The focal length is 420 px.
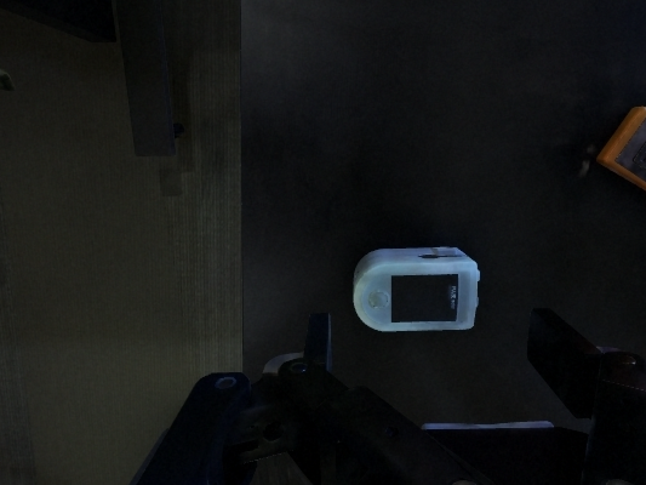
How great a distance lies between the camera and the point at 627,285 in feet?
0.741

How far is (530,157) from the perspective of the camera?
212 mm

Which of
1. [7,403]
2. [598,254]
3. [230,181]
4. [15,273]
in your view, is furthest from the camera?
[7,403]

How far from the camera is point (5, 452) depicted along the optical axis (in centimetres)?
116.3

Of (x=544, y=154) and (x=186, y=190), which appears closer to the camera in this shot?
(x=544, y=154)

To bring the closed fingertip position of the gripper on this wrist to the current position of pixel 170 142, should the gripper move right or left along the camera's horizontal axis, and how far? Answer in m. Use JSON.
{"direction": "left", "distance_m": 0.341}

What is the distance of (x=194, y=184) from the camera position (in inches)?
37.87

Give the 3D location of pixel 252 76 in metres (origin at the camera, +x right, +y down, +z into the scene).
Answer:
(-0.035, -0.083, 0.211)

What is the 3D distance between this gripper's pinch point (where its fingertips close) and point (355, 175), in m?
0.090

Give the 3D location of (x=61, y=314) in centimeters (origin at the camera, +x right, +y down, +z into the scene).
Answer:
(-63.3, 17.5, 105.6)

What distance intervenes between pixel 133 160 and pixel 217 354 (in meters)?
0.499

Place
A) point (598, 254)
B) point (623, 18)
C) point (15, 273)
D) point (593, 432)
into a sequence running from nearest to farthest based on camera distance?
1. point (593, 432)
2. point (623, 18)
3. point (598, 254)
4. point (15, 273)

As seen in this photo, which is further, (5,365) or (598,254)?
(5,365)

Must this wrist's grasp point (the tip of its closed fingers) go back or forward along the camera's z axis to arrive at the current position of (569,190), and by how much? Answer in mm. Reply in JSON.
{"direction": "forward", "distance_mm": 48}

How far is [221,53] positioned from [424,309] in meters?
0.856

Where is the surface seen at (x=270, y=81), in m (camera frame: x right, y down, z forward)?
(-0.026, -0.080, 0.211)

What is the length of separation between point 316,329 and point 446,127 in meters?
0.130

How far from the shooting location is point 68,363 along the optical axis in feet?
3.570

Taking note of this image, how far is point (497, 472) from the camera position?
0.256 ft

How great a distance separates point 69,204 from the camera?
0.988 m

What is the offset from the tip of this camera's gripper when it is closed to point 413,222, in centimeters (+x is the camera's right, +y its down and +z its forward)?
(0.8, -4.4, 5.7)

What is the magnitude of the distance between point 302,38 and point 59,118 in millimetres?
940

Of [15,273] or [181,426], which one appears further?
[15,273]

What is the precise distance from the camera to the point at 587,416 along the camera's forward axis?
0.398ft

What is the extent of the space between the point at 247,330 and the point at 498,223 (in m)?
0.153

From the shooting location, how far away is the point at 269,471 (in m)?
0.267

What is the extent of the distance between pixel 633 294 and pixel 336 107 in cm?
19.7
